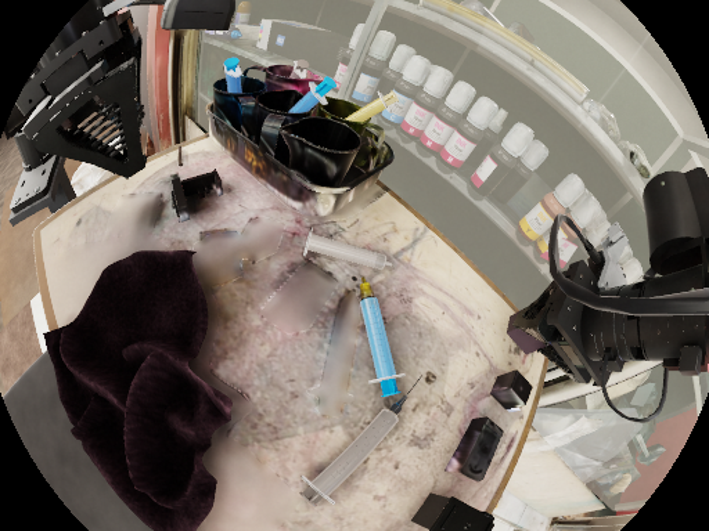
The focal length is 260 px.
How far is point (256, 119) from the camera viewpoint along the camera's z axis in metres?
0.220

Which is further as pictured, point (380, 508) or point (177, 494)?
point (380, 508)

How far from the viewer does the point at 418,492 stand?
144mm

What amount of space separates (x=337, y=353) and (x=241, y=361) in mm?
73

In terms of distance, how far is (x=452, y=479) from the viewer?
6.14 inches

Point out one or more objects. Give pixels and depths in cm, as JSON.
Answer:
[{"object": "black cup", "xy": [319, 154], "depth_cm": 19.9}, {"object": "black tray", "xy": [295, 195], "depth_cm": 23.2}, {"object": "black cartridge", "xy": [478, 447], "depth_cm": 16.0}, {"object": "dark purple cloth", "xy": [162, 480], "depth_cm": 8.6}, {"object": "clear syringe", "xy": [339, 463], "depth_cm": 13.5}]

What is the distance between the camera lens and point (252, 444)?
0.440ft

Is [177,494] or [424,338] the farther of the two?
[424,338]

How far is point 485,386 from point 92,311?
0.361 m

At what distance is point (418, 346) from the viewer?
0.219 metres

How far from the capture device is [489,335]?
0.837 ft

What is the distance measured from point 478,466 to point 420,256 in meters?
0.221

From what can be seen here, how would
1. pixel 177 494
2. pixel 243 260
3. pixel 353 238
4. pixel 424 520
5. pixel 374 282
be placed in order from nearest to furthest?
pixel 177 494 < pixel 424 520 < pixel 243 260 < pixel 374 282 < pixel 353 238

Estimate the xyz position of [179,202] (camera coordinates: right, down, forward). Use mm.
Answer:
(-158, -57, 192)

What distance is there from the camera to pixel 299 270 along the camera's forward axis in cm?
22.1

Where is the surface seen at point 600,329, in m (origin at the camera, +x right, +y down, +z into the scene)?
(0.174, 0.046, 0.120)

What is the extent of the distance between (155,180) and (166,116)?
737 millimetres

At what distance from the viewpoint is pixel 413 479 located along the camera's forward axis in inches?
5.92
